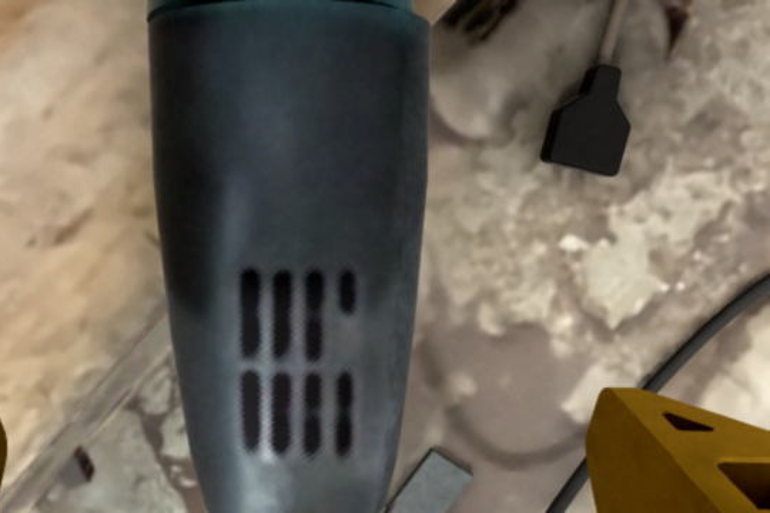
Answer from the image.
tool tip to point [354, 389] along axis: 2.9 cm
closest to end effector among point [107, 294] and point [707, 258]: point [107, 294]
gap fingertips the power cord at [675, 368]: 29.3 cm
lateral correction for point [354, 389]: 1.1 cm right
